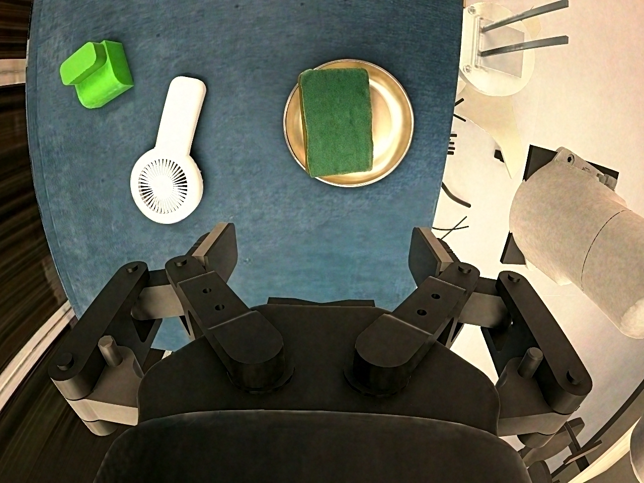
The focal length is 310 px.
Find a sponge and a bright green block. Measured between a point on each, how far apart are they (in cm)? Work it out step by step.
Sponge: at (342, 107), depth ≈ 27.6 cm
Bright green block: at (107, 77), depth ≈ 25.3 cm
Offset across the image ≈ 26.6 cm
Depth offset = 27.6 − 25.3 = 2.3 cm
Total distance = √(offset across the image² + depth offset²) = √(26.6² + 2.3²) = 26.7 cm
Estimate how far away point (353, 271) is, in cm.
39.9
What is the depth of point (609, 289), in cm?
19.5
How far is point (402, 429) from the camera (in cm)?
2.5
